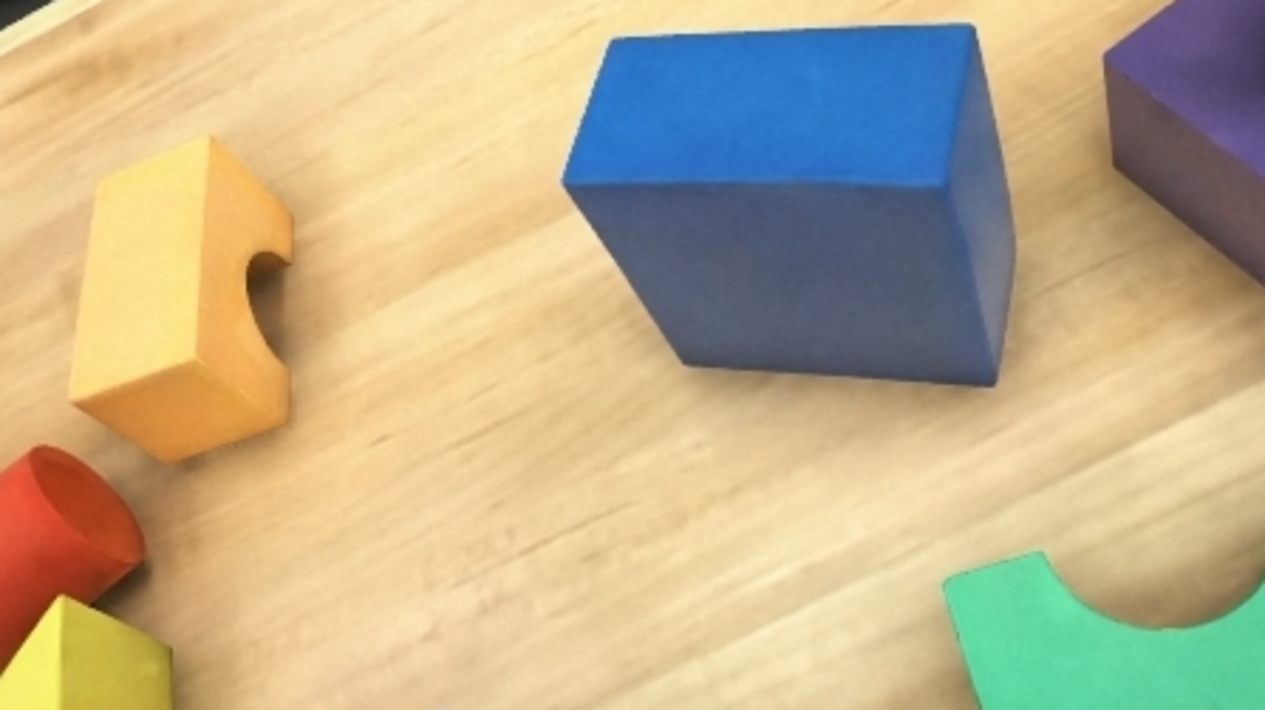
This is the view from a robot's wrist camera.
distance between the blue block at [759, 182] and the light orange arch block at [196, 332] (millimeters) = 159
the blue block at [759, 182] width across (millimeters) = 89
farther from camera (the light orange arch block at [196, 332] vs the blue block at [759, 182]) = light orange arch block
